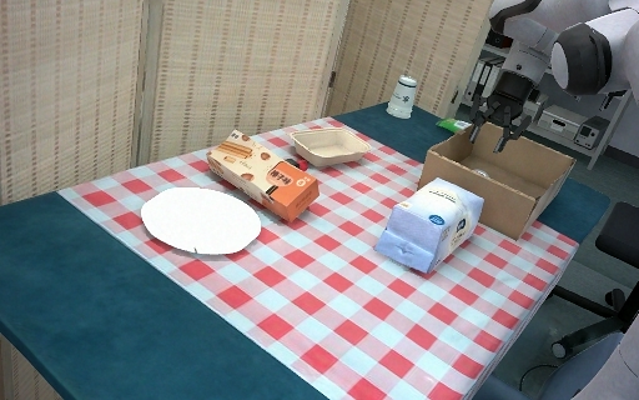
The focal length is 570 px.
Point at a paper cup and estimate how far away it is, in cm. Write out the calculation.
Pixel: (398, 101)
Edges: (399, 111), (406, 76)
Apparent span = sqrt((406 - 399)^2 + (111 - 76)^2) = 36 px
Actual span: about 10.5 cm
Distance = focal length * actual span / apparent span = 570 * 10.5 / 36 = 166.2 cm
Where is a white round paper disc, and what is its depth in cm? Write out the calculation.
Pixel: (185, 208)
Edges: (141, 212), (260, 229)
Apparent span = sqrt((260 - 141)^2 + (229 - 212)^2) = 120 px
Actual span: about 20.3 cm
Distance = focal length * actual span / apparent span = 570 * 20.3 / 120 = 96.4 cm
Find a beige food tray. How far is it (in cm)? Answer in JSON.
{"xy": [328, 139], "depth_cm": 140.4}
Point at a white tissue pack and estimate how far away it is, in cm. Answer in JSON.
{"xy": [429, 228], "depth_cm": 100.6}
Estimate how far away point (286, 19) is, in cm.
140.4
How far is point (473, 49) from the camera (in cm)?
178.2
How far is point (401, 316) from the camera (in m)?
0.906
